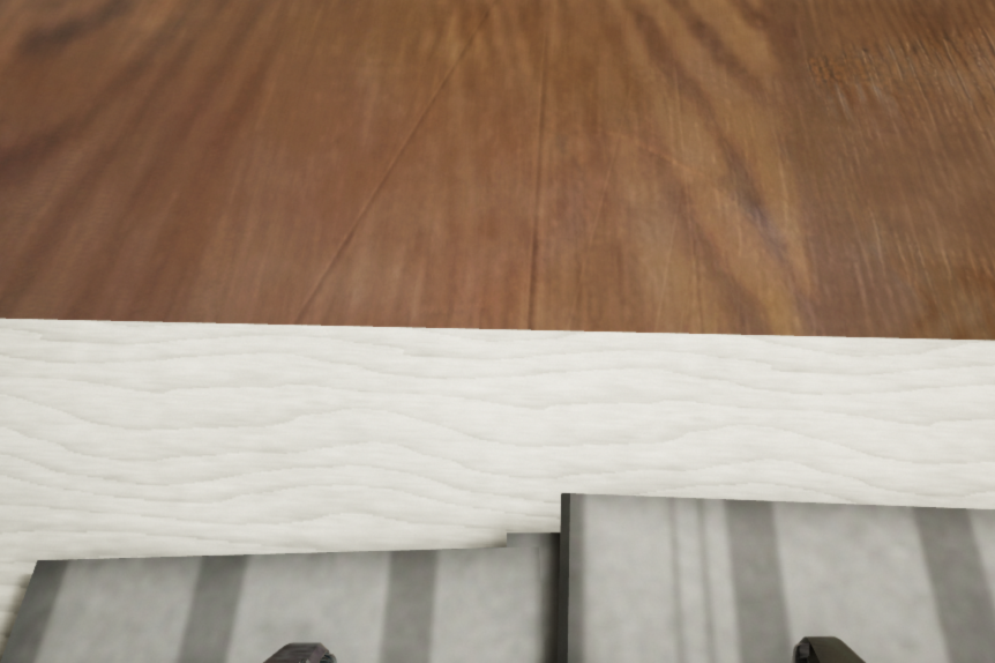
### Ignoring left-right and up-down, how far ahead of the fingers along the tool axis is the spot at (62, 305)? Use a full sentence.
To be level with the spot at (62, 305), the gripper must still advance 20.1 cm.

### Looking at the image, how far left or right of the fingertips is the spot at (695, 515)? Use a full sentence.
The horizontal offset in the image from the tool tip to the spot at (695, 515) is 1.9 cm to the right.

### how far forward along the gripper's axis is the spot at (695, 515) relative to the finger tips
Use a full sentence.
The remaining forward travel before the fingers are even with the spot at (695, 515) is 4.0 cm.

### Left or right of the claw is the spot at (62, 305)? Use a full sentence.
Relative to the gripper, the spot at (62, 305) is on the left.

### How far away along the pointing direction is the spot at (223, 161) from the gripper fingertips? Use a full sentence.
The spot at (223, 161) lies ahead of the gripper tips, along the gripper axis, by 26.3 cm.

### On which side, left or right, of the fingers is the spot at (223, 161)? Use a full sentence.
In the photo, the spot at (223, 161) is found to the left of the gripper.

